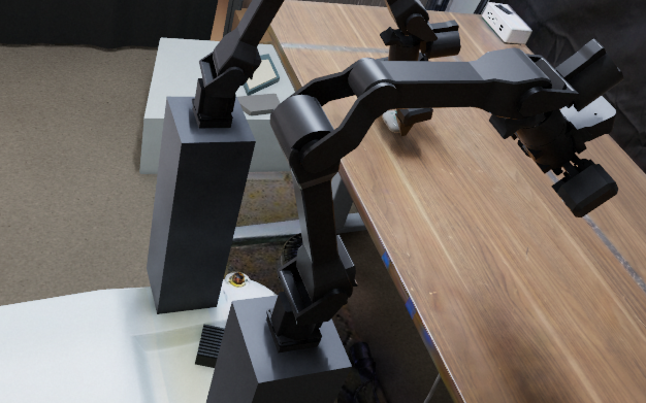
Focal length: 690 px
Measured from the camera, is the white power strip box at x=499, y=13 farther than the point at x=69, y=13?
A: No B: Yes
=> A
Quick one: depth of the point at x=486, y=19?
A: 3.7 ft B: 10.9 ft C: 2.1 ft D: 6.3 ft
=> D
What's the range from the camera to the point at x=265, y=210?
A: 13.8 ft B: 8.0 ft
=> B
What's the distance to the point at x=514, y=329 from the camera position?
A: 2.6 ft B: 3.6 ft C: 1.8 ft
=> B
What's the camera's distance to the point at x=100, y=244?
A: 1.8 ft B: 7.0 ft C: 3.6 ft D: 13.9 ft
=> B
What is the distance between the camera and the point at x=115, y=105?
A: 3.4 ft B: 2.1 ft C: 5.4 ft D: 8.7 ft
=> D
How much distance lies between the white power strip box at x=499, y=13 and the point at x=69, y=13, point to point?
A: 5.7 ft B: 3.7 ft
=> A
